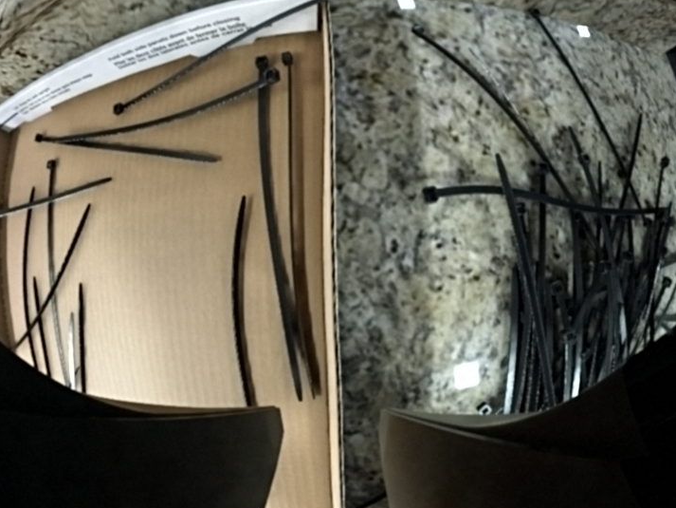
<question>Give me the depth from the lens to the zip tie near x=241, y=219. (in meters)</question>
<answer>0.16m.</answer>
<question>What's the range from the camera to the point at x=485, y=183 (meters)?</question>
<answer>0.16m.</answer>
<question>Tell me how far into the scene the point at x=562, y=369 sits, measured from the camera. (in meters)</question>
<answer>0.14m.</answer>
